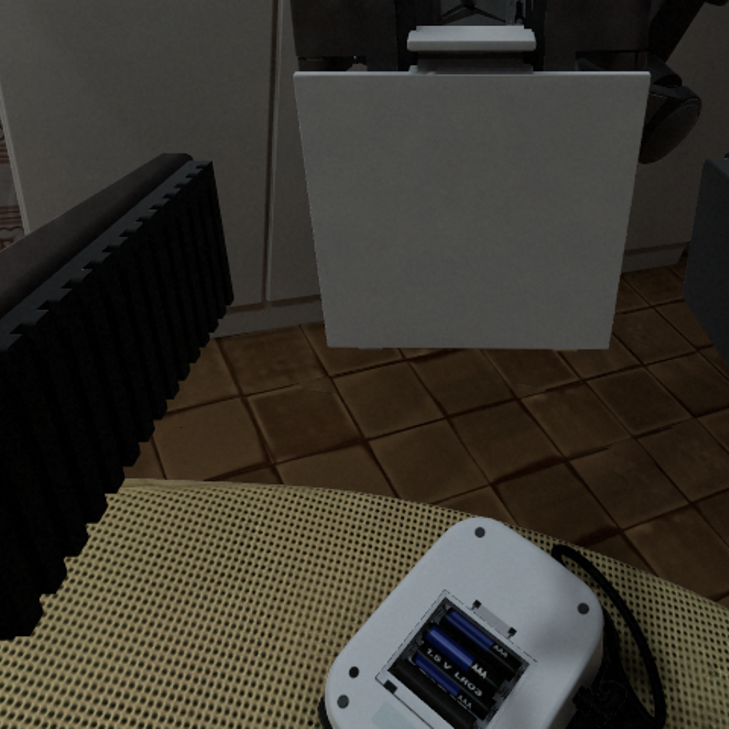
How long is a straight line from the fingertips to the blue black battery at column 453, row 655 in inches? Roughly is fine. 11 inches
Which is nearer the gripper: pixel column 427, row 164, or pixel column 152, row 705? pixel column 427, row 164
how far ahead along the gripper direction is pixel column 161, row 550
[inches] Roughly is fine. 8 inches
Estimate the left/right move needed to align the gripper with pixel column 161, row 550. [inches] Roughly is fine. left: 6 inches
depth from camera for the white battery cover at column 433, row 184
[inches] Roughly is fine. 5 inches
